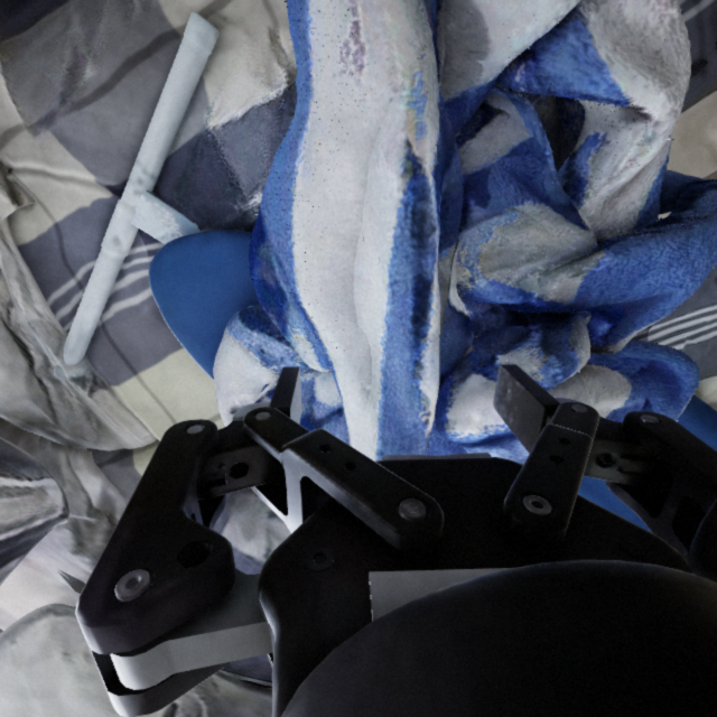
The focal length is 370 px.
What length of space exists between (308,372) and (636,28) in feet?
0.915

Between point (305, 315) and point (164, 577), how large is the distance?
0.649ft

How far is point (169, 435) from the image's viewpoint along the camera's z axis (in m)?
0.102

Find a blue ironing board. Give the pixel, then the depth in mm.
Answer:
(204,279), 327 mm

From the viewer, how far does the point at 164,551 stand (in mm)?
68

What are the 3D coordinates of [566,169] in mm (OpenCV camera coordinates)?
(130, -118, 232)

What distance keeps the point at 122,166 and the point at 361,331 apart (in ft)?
0.886

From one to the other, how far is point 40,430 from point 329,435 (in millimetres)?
483

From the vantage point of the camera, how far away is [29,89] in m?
0.302

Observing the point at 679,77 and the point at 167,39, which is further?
the point at 167,39

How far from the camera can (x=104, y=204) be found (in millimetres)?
334

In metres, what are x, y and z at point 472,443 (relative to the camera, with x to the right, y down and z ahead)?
(0.076, 0.056, 0.246)

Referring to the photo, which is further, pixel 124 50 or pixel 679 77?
pixel 124 50

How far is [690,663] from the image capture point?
3.1cm

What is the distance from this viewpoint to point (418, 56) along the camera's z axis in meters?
0.182

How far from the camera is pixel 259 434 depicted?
0.342 feet

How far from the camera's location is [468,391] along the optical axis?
23.9cm

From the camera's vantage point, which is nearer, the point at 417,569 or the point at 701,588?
the point at 701,588
